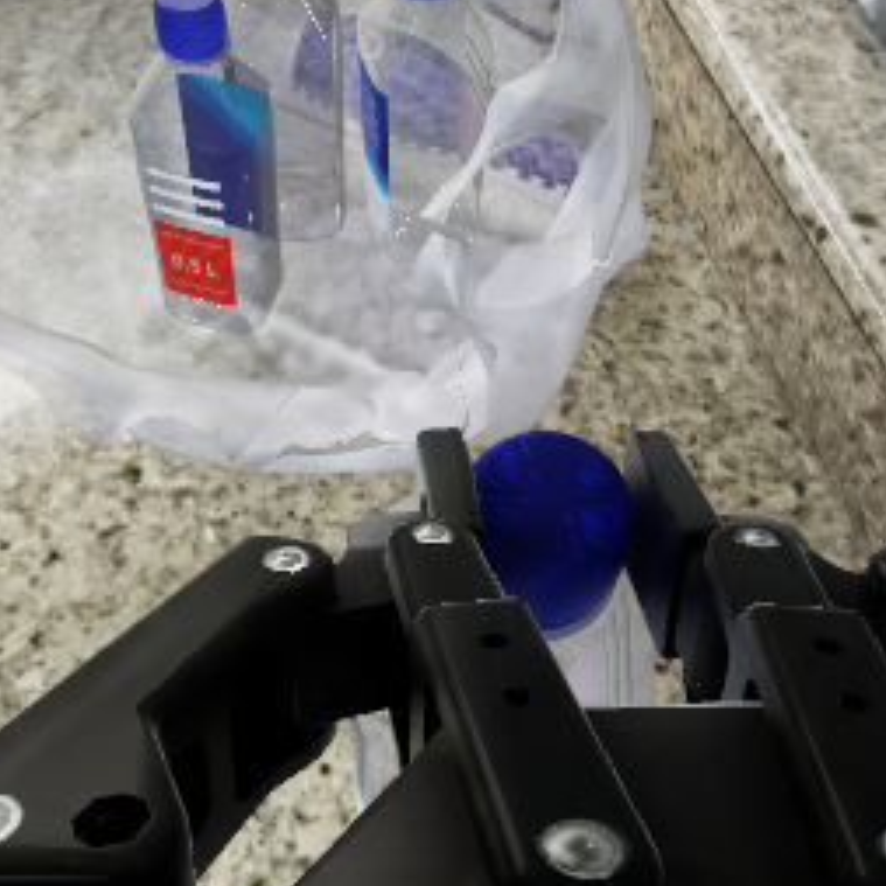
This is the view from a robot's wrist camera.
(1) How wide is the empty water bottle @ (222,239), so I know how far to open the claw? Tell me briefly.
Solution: Maybe 6.9 cm.
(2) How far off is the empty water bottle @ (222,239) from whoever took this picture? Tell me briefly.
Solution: Estimated at 48.5 cm.
